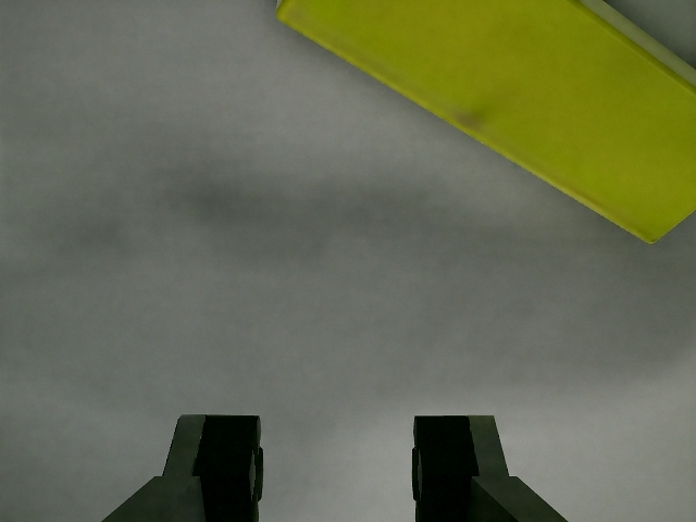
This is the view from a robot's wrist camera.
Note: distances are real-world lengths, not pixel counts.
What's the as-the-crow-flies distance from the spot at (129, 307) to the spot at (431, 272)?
2.9 inches

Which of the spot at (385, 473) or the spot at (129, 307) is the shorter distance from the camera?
The spot at (129, 307)

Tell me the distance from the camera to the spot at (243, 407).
8.7 inches

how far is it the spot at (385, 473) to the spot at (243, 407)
2.1 inches

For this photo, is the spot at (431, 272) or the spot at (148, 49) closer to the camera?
The spot at (148, 49)

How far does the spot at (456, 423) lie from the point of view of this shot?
5.5 inches

